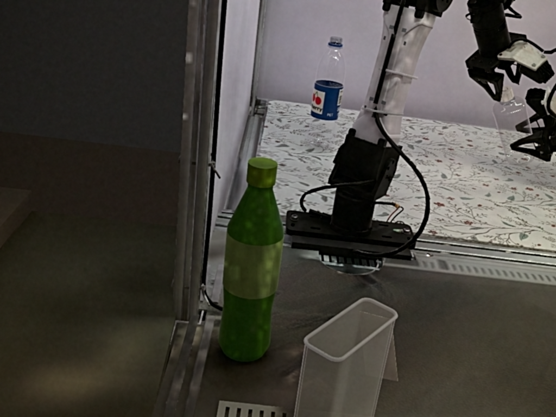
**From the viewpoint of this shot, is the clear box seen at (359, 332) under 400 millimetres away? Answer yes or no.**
No.

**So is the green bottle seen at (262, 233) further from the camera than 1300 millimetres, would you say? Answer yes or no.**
No.

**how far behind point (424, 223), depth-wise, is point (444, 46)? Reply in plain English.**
With point (424, 223) set to zero depth, point (444, 46) sits at 792 millimetres.

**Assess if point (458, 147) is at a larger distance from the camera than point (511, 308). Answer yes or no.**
Yes.

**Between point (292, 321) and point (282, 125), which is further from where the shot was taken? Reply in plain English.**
Out of point (282, 125) and point (292, 321), the one further from the camera is point (282, 125).

